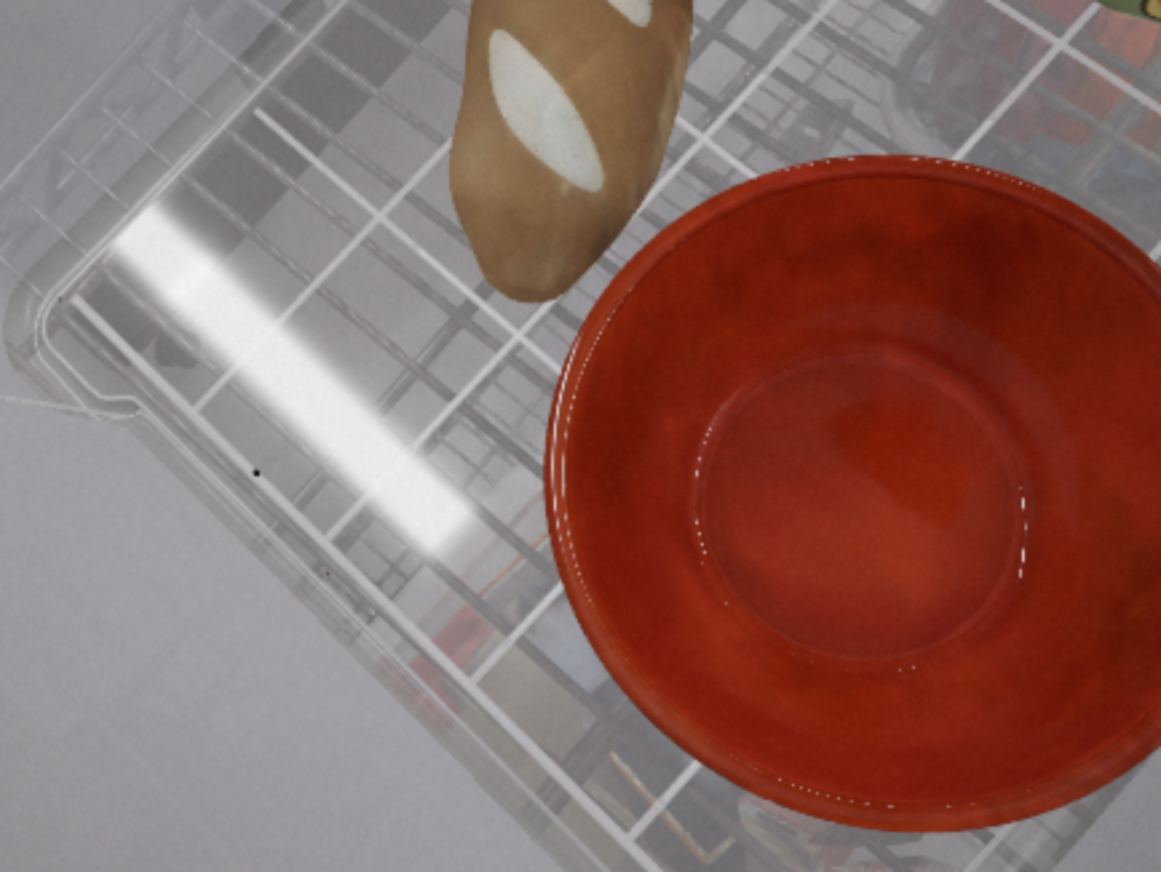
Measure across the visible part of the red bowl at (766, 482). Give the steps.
Actual span ≈ 15.8 cm
Edges: (904, 155), (904, 831)
Span in the image = 831 - 155 = 676 px
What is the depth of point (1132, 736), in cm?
27.1
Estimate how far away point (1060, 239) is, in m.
0.306
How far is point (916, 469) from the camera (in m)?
0.342
